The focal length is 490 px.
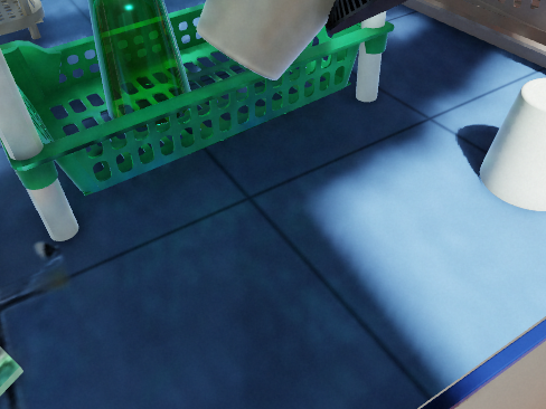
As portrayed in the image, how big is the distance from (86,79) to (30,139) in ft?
0.718

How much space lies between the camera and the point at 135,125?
344mm

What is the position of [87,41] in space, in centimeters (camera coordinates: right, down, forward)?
(-19.2, -16.9, 49.0)

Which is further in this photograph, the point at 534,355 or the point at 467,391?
the point at 534,355

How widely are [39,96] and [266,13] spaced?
1.133ft

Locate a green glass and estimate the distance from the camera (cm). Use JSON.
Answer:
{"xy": [128, 69], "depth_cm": 40.4}

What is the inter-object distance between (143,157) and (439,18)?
44.6 centimetres

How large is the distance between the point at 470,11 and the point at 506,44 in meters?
0.114

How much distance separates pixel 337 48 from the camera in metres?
0.416

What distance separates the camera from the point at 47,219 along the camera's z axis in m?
0.357

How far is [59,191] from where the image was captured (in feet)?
1.153

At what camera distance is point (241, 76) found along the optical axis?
387mm

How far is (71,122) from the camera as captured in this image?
1.484 feet

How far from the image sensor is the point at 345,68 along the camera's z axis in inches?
18.10

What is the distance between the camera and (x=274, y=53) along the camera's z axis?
0.236 meters

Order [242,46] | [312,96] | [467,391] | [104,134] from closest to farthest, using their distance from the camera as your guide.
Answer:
[242,46] → [467,391] → [104,134] → [312,96]

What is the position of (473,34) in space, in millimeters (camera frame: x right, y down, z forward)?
(248, -212, 591)

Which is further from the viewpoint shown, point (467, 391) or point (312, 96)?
point (312, 96)
